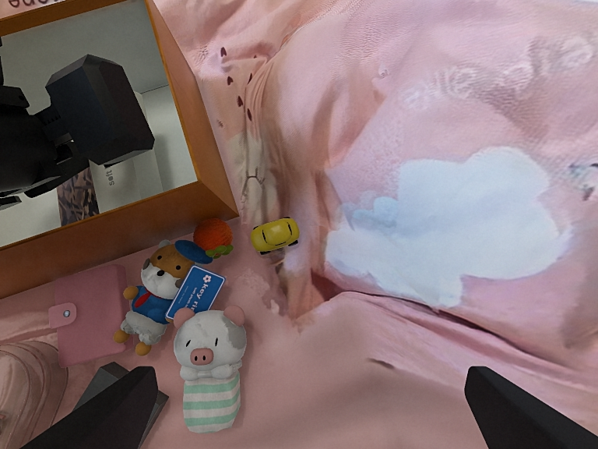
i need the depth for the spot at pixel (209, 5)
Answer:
around 0.358 m
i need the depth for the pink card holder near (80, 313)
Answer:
around 0.278 m
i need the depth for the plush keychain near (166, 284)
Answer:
around 0.259 m
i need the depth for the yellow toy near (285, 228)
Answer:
around 0.286 m
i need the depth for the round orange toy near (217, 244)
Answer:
around 0.273 m
